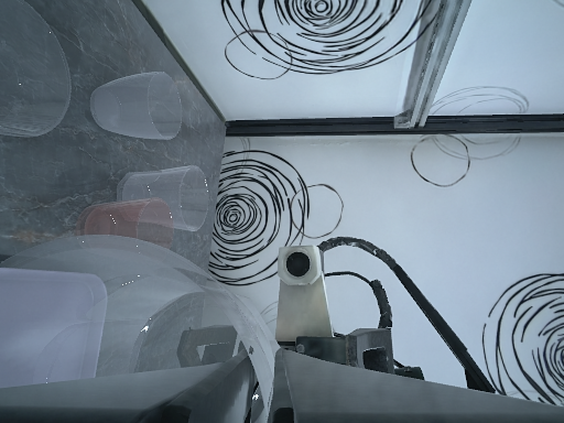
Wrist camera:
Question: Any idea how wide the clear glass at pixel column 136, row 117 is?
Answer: I'd say 66 mm.

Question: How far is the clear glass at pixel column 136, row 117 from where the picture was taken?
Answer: Its depth is about 369 mm.

